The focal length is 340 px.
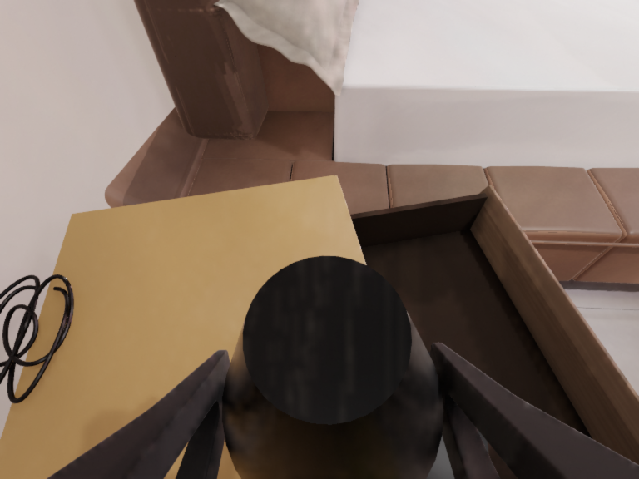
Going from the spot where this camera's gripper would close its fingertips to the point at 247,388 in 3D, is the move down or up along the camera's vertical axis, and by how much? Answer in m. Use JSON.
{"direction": "up", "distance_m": 0.017}

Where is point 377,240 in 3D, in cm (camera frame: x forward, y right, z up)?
(62.3, 10.6, -0.2)

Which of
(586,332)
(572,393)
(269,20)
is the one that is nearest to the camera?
(586,332)

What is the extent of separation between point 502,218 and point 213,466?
585 mm

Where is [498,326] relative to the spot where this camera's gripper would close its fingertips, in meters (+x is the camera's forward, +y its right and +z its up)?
(0.428, 0.281, -0.098)

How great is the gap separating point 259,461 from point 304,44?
2.260ft

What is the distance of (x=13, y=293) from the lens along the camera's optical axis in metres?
0.406

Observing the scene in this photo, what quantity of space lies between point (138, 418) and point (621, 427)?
54.6 cm

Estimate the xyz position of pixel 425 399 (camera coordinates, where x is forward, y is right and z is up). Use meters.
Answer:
(0.061, 0.019, -0.029)

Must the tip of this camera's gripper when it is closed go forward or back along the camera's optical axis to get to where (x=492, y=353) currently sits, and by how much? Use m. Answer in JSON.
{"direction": "forward", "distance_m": 0.404}

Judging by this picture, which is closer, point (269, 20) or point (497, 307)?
point (497, 307)

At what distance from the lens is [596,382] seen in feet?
1.389

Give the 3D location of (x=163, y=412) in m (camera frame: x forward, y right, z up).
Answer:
(0.072, -0.033, -0.037)

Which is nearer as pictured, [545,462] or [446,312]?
[545,462]

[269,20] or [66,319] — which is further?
[269,20]

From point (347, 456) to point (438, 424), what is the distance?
0.147ft

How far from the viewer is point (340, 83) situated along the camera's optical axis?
0.631 m

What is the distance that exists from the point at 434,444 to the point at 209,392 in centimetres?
5.8

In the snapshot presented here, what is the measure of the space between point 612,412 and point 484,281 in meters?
0.233

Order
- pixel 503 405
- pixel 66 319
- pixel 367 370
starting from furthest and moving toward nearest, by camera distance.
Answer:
pixel 66 319
pixel 503 405
pixel 367 370

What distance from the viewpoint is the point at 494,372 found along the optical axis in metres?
0.497

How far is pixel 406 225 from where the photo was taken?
60.3 centimetres

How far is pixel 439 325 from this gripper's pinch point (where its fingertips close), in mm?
480

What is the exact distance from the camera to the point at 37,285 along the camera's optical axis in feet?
1.366

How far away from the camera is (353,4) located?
80.9cm

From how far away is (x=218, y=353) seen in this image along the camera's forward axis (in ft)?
0.335

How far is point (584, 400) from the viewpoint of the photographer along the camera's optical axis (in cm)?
44.8
